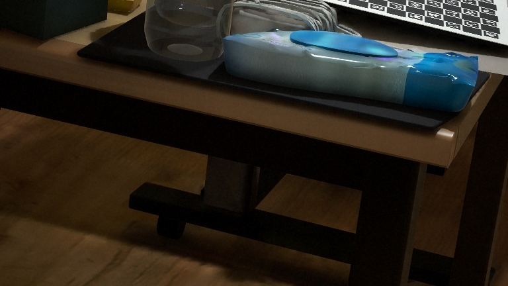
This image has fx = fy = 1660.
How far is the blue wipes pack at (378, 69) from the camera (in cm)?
147.8
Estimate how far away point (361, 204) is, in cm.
154.8
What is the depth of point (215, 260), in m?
2.957
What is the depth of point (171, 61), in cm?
152.1
